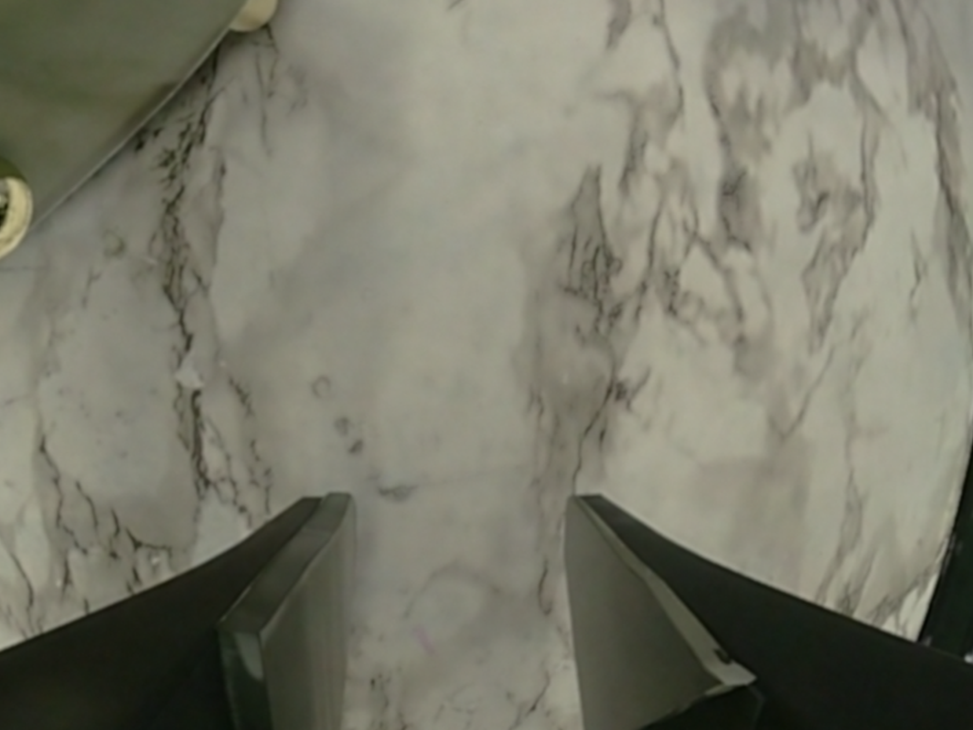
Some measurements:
**how far forward must the claw go to be level with the spot at pixel (918, 448)**
10.6cm

**side-to-side offset of the spot at pixel (72, 577) from fingertips**
Left 11.3cm

**please estimate depth for the spot at pixel (72, 577)**
16.6cm

**In this wrist-cam shot, is the spot at pixel (918, 448) on the left or the right side of the fingers?**
Right

